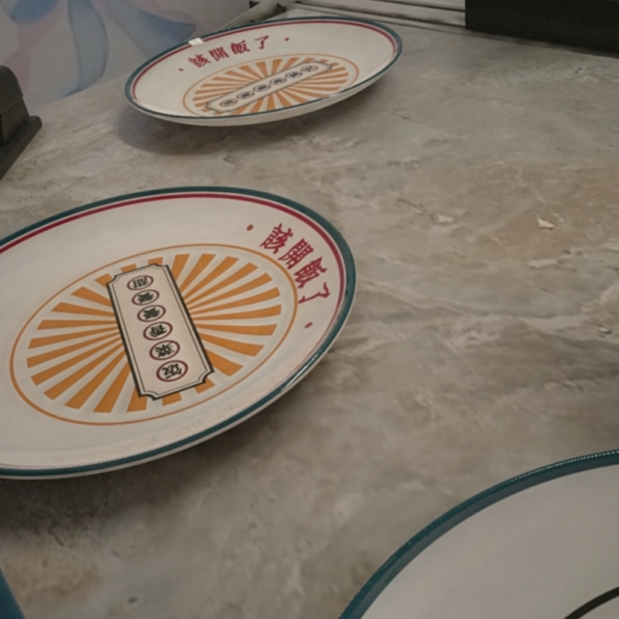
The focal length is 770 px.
Distance between pixel (61, 444) and the grey metal strip at (258, 14) please
Measure in m. Just the number.
=> 0.501
I want the one farther from the camera, the grey metal strip at (258, 14) or the white plate at (279, 84).
=> grey metal strip
Estimate depth: pixel (600, 445). Measure in m. Just the number.
=> 0.228
From this vantage point, how far off is pixel (217, 553), in m? Just the number.
=> 0.215
What distance is pixel (61, 444) from the camera at, in m? Just the number.
=> 0.246
For this image, determine the depth of pixel (413, 353). Measure in m. Just the number.
=> 0.274
